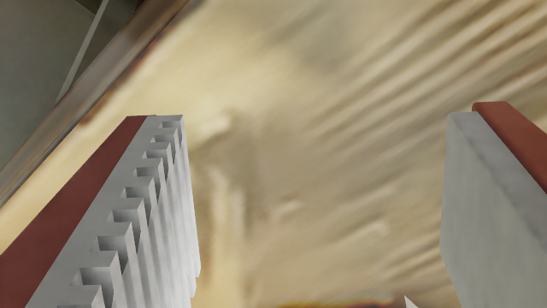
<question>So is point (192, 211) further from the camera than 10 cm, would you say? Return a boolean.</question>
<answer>False</answer>
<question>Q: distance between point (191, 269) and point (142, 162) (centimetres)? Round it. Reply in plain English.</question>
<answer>Taking depth into account, point (191, 269) and point (142, 162) are 2 cm apart.</answer>
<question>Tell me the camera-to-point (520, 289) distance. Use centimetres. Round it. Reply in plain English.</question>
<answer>The camera is separated from point (520, 289) by 5 cm.</answer>
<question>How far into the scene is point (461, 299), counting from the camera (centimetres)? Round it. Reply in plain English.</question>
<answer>The depth of point (461, 299) is 6 cm.</answer>
